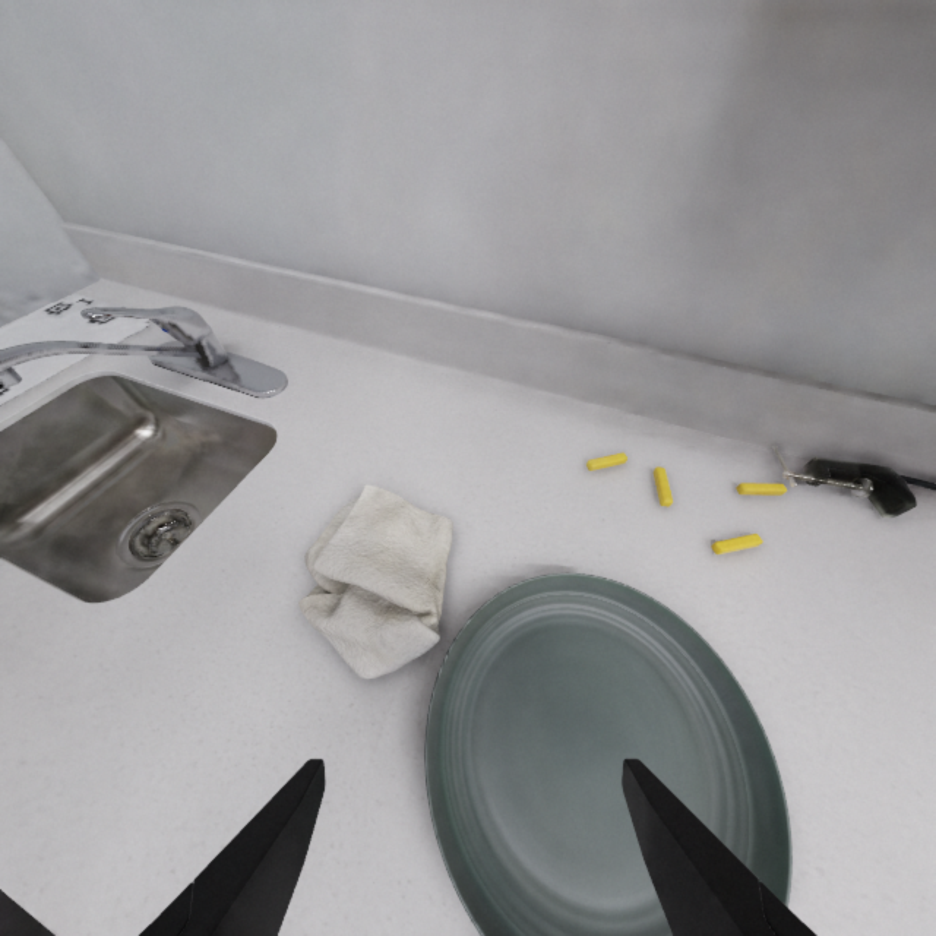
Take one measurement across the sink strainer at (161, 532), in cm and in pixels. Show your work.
Physical size ≈ 5.9 cm
Edges: (149, 520), (175, 546)
Size in the image = sqrt((175 - 149)^2 + (546 - 520)^2) = 37 px
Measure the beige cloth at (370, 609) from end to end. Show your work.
Physical size ≈ 18.1 cm
Edges: (362, 678), (385, 489)
Size in the image = sqrt((385 - 362)^2 + (678 - 489)^2) = 190 px
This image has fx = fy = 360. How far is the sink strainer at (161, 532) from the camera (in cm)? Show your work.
Depth = focal length * physical size / size in the image = 360 * 5.9 / 37 = 57.4 cm
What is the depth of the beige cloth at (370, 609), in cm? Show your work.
Depth = focal length * physical size / size in the image = 360 * 18.1 / 190 = 34.3 cm
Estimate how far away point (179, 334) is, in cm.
49.1
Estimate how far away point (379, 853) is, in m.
0.252
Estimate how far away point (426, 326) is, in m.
0.542
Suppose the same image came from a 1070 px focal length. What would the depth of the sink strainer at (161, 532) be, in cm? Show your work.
Depth = focal length * physical size / size in the image = 1070 * 5.9 / 37 = 170.6 cm
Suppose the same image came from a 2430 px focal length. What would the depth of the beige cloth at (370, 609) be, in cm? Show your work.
Depth = focal length * physical size / size in the image = 2430 * 18.1 / 190 = 231.5 cm
